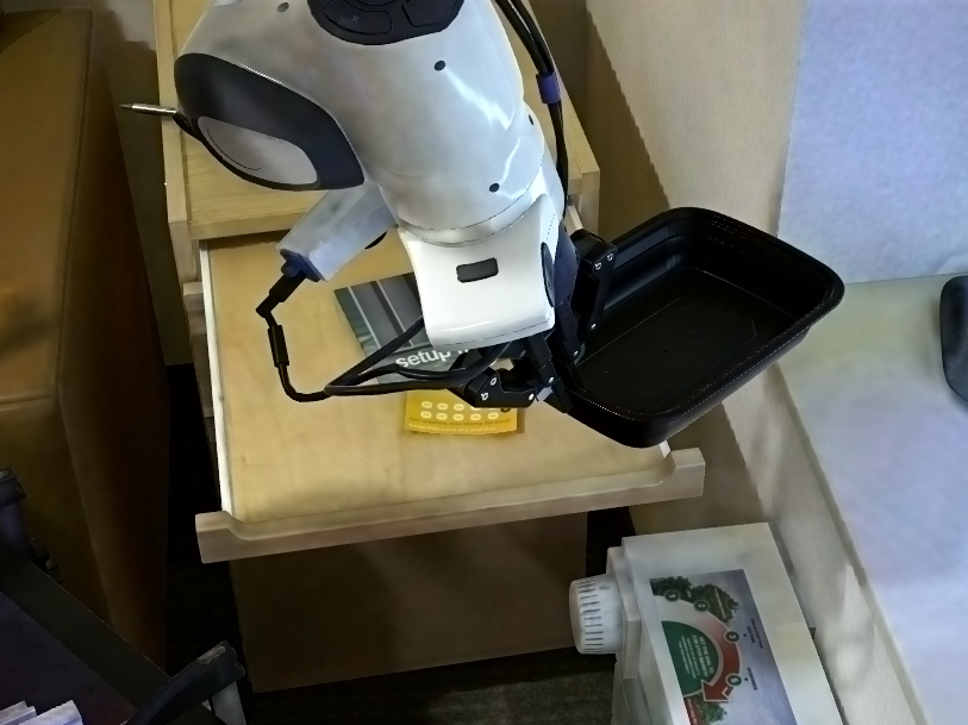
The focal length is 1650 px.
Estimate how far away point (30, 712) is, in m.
0.989
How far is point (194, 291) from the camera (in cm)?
150.4
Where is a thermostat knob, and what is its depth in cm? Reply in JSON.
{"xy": [592, 614], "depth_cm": 130.8}
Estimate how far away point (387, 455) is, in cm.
129.3
